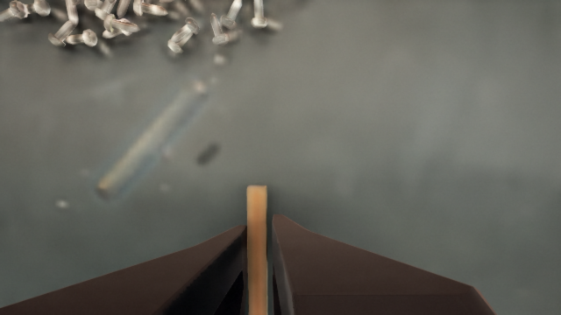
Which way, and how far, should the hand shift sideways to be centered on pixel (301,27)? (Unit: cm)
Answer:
1.2 centimetres to the right
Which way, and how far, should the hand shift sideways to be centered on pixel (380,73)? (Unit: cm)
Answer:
3.4 centimetres to the right
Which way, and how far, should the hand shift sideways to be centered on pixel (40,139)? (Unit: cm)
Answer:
6.4 centimetres to the left
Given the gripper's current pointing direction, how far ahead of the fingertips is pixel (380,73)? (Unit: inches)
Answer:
Roughly 0.4 inches
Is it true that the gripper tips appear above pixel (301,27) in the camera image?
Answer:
No
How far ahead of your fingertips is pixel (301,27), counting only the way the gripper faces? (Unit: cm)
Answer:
Roughly 1.2 centimetres
